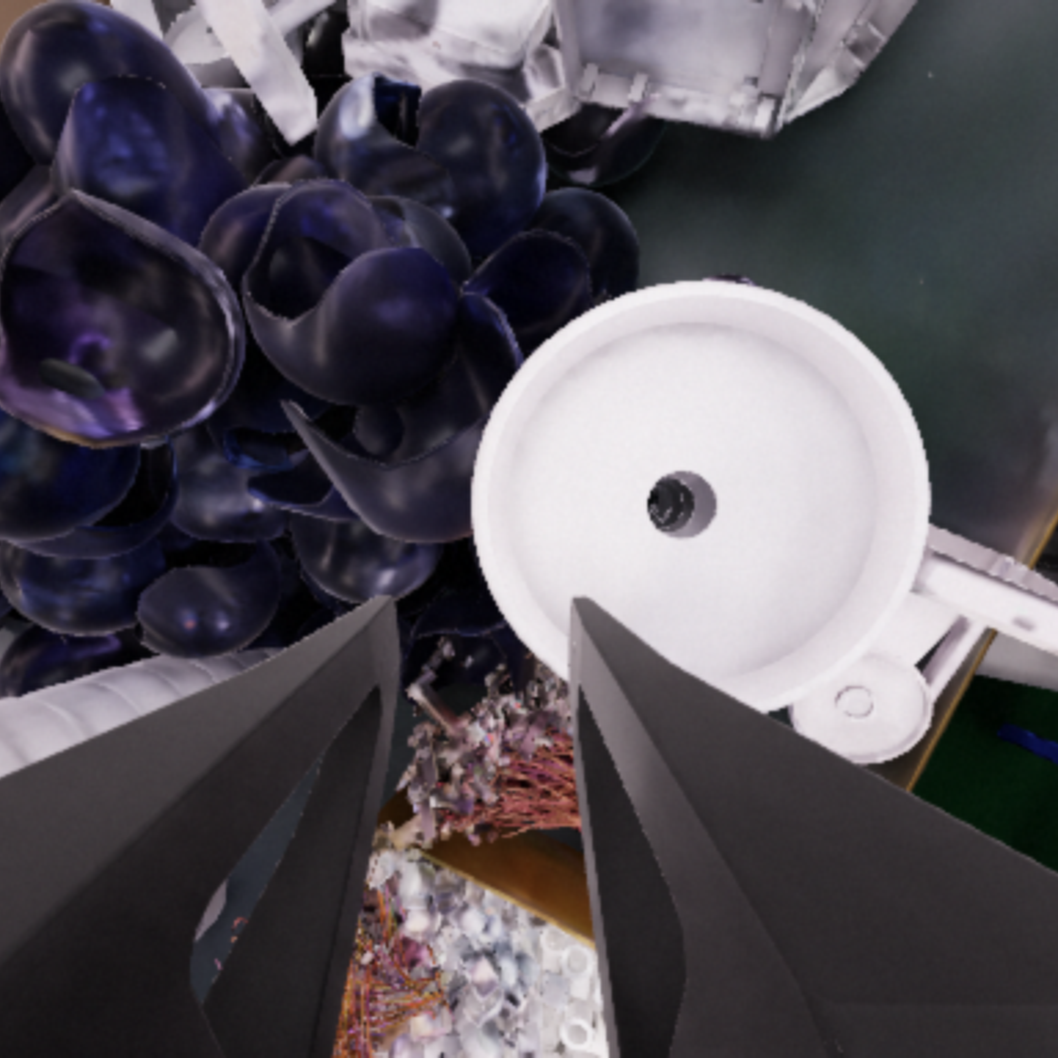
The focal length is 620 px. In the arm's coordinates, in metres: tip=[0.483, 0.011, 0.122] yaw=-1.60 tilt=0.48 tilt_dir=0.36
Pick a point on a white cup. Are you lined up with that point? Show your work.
White cup: at (797, 574)
Spot straight below the gripper: (535, 584)
Gap right in the image ≈ 0.061 m
Gap up in the image ≈ 0.004 m
Image right, in the arm's axes = (cos(yaw), sin(yaw)) = (cos(-1.60), sin(-1.60)) = (-0.029, -1.000)
Image up, in the arm's axes = (-sin(yaw), cos(yaw)) = (1.000, -0.029)
Move = gap right × image right + gap up × image up = 0.061 × (-0.029, -1.000) + 0.004 × (1.000, -0.029) = (0.002, -0.061) m
New position = tip + move = (0.483, 0.011) + (0.002, -0.061) = (0.485, -0.050) m
Length of the move = √(0.002² + (-0.061)²) = 0.061 m
Lined up (within 0.02 m)? 0.061 ≥ 0.02, so no
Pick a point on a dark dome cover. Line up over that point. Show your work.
Dark dome cover: at (95, 293)
Spot straight below the gripper: (535, 584)
Gap right in the image ≈ -0.240 m
Gap up in the image ≈ 0.124 m
Image right, in the arm's axes = (cos(yaw), sin(yaw)) = (cos(-1.60), sin(-1.60)) = (-0.029, -1.000)
Image up, in the arm's axes = (-sin(yaw), cos(yaw)) = (1.000, -0.029)
Move = gap right × image right + gap up × image up = -0.240 × (-0.029, -1.000) + 0.124 × (1.000, -0.029) = (0.131, 0.236) m
New position = tip + move = (0.483, 0.011) + (0.131, 0.236) = (0.614, 0.247) m
Length of the move = √(0.131² + 0.236²) = 0.270 m
Lined up already (within 0.02 m)? 0.270 ≥ 0.02, so no
